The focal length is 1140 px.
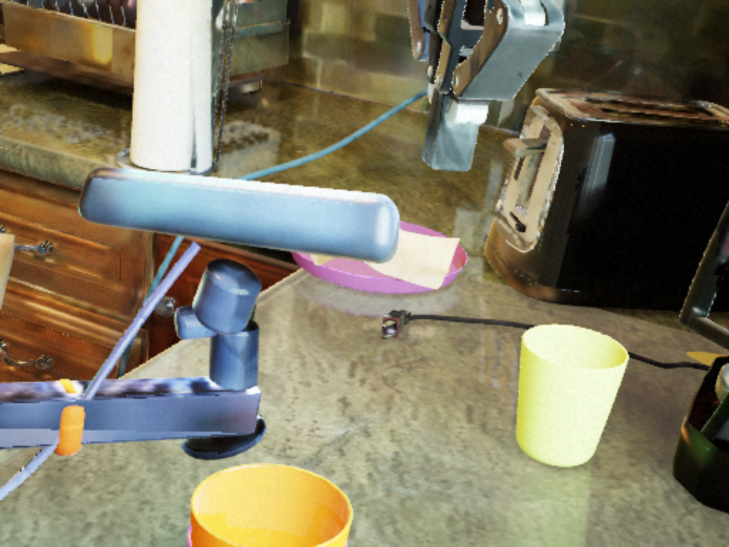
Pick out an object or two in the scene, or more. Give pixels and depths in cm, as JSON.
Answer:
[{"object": "white paper towel roll", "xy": [170, 99], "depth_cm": 132.7}, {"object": "blue cable", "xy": [271, 168], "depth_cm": 135.4}, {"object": "yellow-green cup", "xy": [557, 418], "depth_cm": 79.4}]

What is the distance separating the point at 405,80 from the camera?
6.051 ft

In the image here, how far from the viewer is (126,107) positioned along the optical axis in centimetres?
164.3

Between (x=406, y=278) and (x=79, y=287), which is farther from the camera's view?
(x=79, y=287)

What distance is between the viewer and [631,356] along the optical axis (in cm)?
101.7

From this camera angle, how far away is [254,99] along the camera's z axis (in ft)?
5.886

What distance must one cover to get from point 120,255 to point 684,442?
2.663 ft

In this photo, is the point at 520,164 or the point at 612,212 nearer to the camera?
the point at 612,212

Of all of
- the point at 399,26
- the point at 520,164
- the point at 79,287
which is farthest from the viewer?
the point at 399,26

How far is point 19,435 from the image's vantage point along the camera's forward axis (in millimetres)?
559

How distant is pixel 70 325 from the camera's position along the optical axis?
1463mm

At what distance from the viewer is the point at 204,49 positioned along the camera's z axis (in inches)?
51.84

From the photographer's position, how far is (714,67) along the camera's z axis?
1.644m

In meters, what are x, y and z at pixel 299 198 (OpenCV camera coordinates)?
(-0.033, -0.038, 0.575)

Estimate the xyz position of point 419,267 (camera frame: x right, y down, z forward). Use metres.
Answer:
(0.053, -0.006, 1.105)

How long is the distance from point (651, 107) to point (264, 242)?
0.709 m

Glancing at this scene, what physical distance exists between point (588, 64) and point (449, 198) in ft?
1.448

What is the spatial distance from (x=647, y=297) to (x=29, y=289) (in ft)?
2.655
